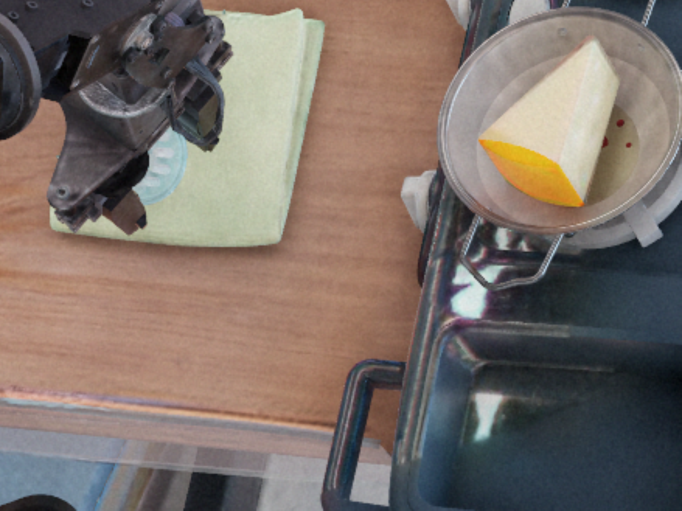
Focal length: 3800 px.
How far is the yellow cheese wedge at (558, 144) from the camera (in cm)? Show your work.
Physical size ≈ 5.5 cm
Edge pixels: (513, 187), (616, 92)
Size in pixels = √((616 - 513)² + (187 - 92)²) = 140 px
Depth = focal length · physical size / size in pixels = 3800 · 5.5 / 140 = 149.3 cm
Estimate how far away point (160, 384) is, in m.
1.575
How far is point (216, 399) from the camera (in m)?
1.562
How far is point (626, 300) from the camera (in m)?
1.462
